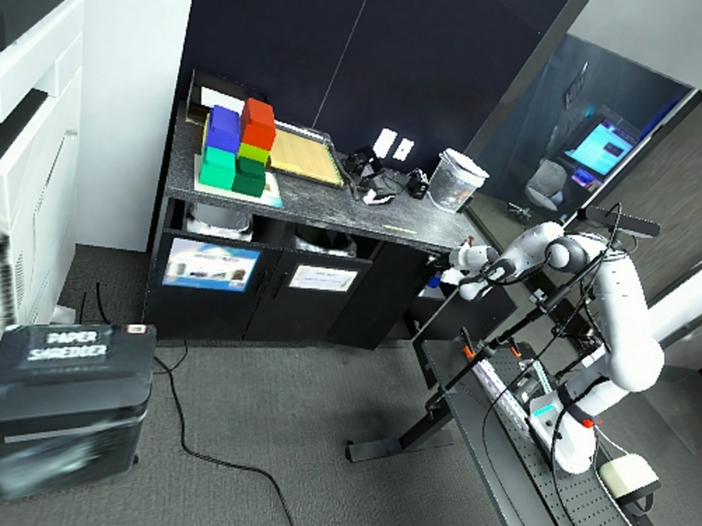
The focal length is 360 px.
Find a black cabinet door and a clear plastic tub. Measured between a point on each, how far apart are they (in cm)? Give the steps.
Black cabinet door: pixel (290, 305), depth ≈ 159.2 cm
Clear plastic tub: pixel (456, 174), depth ≈ 179.6 cm
Difference in the image plane ≈ 100.0 cm
Depth difference = 179.6 − 159.2 = 20.4 cm
Distance = √(difference in the image plane² + depth difference²) = √(100.0² + 20.4²) = 102.1 cm
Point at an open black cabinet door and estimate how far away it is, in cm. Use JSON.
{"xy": [376, 319], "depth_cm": 183.3}
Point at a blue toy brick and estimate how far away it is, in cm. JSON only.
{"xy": [223, 136], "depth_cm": 113.2}
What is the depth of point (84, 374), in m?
0.905
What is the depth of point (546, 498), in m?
0.978
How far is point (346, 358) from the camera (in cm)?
200.0
